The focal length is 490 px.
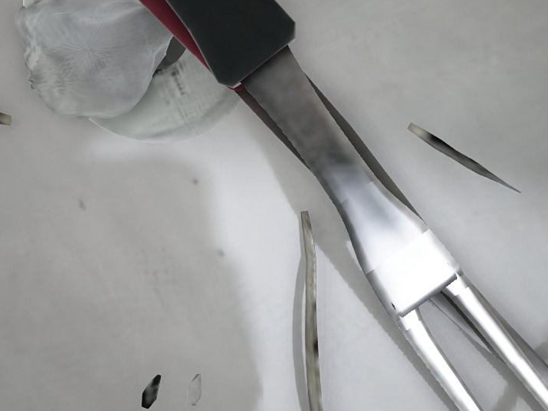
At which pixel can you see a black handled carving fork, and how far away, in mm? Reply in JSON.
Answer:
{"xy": [402, 246], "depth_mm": 103}

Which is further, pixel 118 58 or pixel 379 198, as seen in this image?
pixel 118 58

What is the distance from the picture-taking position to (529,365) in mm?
107

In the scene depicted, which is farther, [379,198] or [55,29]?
[55,29]

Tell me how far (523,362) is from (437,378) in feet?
0.06

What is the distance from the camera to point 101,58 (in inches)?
4.80

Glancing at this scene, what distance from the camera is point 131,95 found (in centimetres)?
12.7

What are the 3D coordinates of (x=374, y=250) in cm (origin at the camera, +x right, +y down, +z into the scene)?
(2.1, 0.9, 10.2)

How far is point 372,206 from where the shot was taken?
9.9 cm

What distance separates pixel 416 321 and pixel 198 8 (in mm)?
77

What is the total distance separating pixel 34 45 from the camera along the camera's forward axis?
12.4 centimetres

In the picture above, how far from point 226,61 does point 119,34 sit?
0.152ft

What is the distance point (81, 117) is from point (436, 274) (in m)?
0.10

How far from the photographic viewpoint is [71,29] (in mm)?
120

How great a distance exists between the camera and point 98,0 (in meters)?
0.12

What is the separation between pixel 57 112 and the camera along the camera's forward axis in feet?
0.43

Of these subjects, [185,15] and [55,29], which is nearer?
[185,15]

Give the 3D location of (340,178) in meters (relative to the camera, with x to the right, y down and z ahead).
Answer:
(0.013, -0.005, 0.097)
